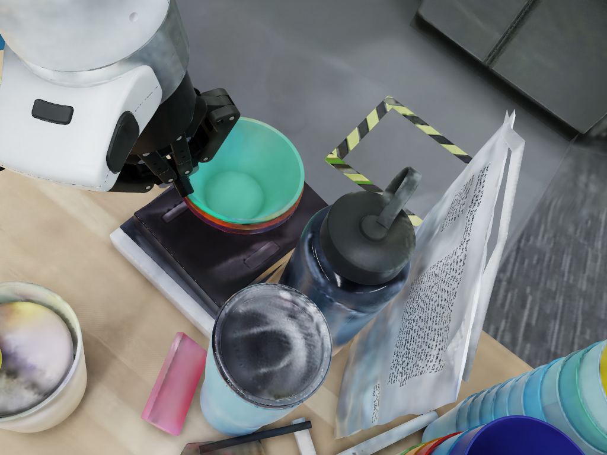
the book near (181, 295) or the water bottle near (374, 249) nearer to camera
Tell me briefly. The water bottle.
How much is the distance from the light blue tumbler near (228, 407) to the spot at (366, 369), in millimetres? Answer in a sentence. I'd say 141 mm.
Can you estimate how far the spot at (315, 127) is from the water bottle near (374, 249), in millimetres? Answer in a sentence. I'd say 1723 mm.
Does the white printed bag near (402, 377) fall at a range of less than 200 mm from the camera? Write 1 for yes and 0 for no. 0
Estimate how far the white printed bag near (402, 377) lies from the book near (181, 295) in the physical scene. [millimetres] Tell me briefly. Around 243 mm.
